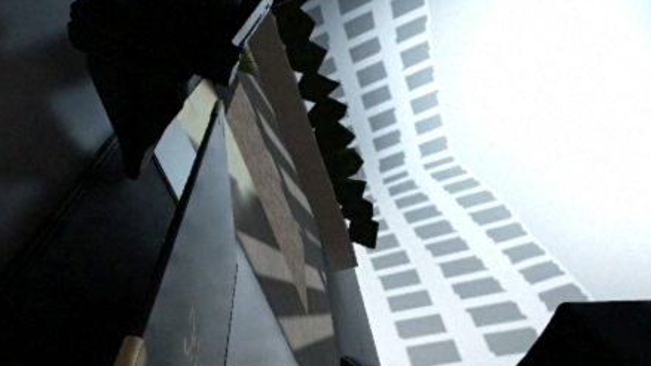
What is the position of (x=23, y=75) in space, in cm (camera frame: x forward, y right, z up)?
(17.7, -14.0, 5.0)

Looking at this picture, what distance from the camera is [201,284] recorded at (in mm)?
202

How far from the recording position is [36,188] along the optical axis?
0.556ft

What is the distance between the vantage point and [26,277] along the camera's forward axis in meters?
0.148

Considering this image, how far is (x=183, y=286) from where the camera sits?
166mm

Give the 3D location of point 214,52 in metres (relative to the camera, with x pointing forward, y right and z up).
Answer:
(0.180, -0.049, 0.056)

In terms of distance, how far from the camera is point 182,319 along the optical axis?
16.3 centimetres

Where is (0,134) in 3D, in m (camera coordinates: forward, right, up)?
(0.155, -0.132, 0.019)

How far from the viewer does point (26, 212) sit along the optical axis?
0.160 meters

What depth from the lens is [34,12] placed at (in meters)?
0.197

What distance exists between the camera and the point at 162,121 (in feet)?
0.662

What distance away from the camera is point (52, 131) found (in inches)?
7.45
